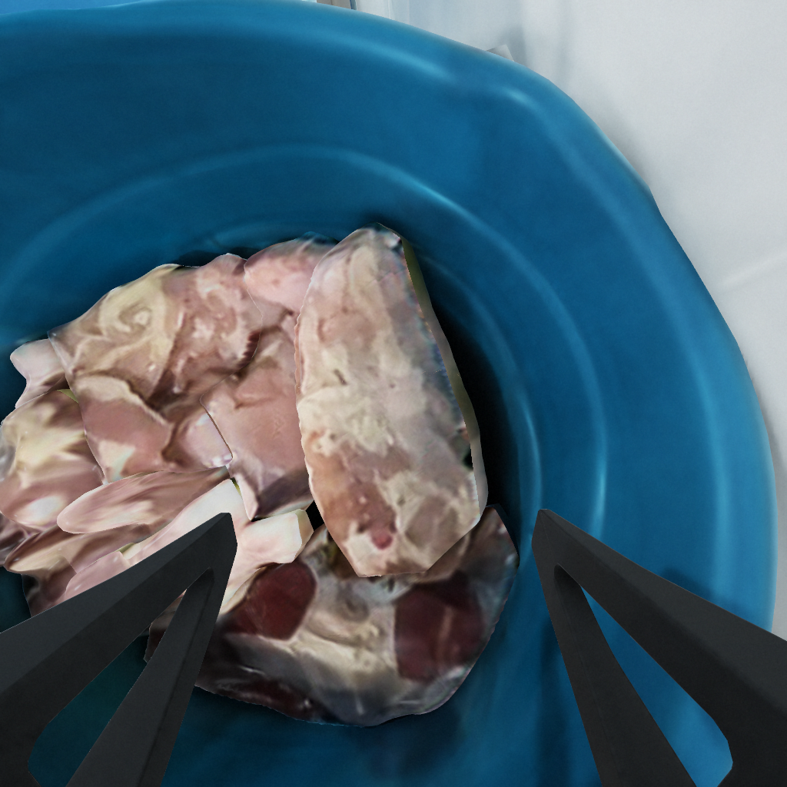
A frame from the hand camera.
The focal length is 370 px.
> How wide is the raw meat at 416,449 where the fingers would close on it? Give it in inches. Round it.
Probably around 4 in.
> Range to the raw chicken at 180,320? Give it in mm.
Depth: 229 mm.
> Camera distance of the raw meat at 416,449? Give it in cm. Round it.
Roughly 21 cm from the viewpoint.
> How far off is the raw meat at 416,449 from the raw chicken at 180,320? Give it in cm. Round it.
16 cm or so.
